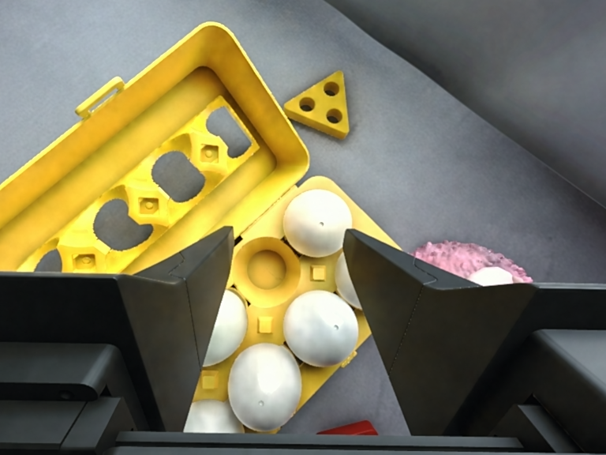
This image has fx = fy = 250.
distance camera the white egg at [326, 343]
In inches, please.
About 4.7 in

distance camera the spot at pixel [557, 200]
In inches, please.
About 8.4 in

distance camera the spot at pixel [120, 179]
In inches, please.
About 5.3 in

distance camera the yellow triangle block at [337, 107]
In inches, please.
About 7.4 in

